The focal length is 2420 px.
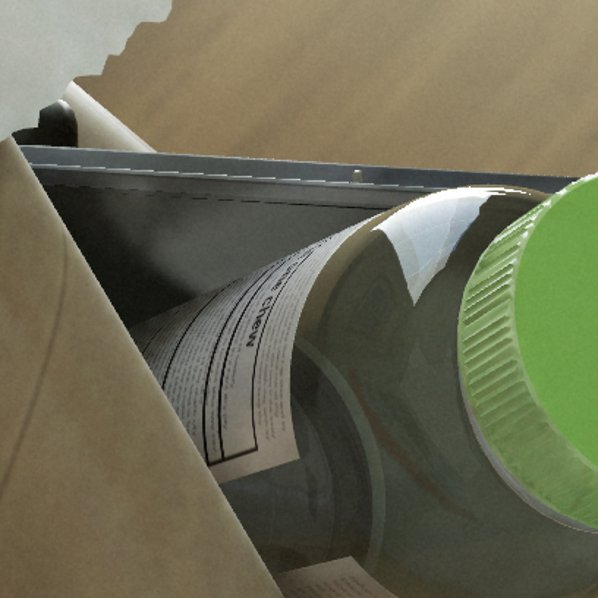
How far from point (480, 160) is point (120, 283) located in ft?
3.782

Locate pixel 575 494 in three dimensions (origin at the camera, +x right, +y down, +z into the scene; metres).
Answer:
(0.045, 0.032, 0.391)

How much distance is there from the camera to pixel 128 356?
42.3cm

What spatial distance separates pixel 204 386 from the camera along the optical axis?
1.482 feet

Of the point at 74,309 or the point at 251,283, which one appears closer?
the point at 74,309

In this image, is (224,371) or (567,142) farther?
(567,142)

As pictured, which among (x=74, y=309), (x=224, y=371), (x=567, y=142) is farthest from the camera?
(x=567, y=142)

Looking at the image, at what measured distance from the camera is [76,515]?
1.352ft

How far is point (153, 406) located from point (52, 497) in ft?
0.083

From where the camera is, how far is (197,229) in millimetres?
491

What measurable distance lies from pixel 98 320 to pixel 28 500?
3.4 centimetres

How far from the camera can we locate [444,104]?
167.9cm

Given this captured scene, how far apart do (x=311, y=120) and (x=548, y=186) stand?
1.223 m

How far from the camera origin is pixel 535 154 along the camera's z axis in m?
1.663

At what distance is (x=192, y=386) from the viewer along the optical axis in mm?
456

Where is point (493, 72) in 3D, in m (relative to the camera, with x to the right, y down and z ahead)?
(0.135, -0.158, 1.684)

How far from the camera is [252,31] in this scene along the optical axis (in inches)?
67.22
